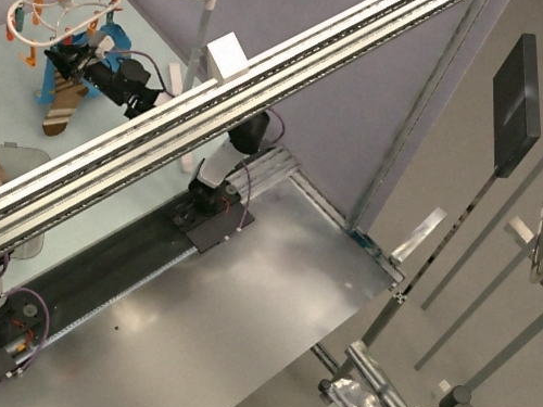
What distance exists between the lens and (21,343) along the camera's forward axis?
2.06m

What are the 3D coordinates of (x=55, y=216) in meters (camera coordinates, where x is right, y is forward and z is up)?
(-0.266, 1.128, -0.016)

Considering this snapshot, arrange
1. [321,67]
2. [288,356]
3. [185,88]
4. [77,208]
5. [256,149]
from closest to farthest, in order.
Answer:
[77,208] < [321,67] < [256,149] < [288,356] < [185,88]

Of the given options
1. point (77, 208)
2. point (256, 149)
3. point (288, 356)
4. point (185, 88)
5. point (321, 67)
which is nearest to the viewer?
point (77, 208)

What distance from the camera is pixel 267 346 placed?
2.19 metres

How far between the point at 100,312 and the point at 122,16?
0.95 m

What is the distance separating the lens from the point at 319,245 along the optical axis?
7.812 ft

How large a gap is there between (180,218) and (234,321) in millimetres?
298

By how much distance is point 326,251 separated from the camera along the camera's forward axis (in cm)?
237.7

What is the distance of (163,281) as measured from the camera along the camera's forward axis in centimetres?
222.7

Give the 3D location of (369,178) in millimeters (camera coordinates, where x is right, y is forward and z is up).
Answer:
(245, 2254, 62)

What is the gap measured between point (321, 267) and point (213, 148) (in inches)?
17.66

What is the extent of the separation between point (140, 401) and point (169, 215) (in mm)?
492

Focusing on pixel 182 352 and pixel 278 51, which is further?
pixel 182 352

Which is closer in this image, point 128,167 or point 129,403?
point 128,167

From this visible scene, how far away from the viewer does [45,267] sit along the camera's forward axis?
217.8 centimetres

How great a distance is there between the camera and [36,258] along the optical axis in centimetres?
218.5

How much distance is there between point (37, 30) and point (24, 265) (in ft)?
2.43

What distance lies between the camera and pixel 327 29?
1.45 m

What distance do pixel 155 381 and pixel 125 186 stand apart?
0.99 metres

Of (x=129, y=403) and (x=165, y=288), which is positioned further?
(x=165, y=288)

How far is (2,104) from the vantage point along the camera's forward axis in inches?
94.50

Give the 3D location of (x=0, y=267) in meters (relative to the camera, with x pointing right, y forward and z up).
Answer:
(-0.528, 1.779, -0.125)
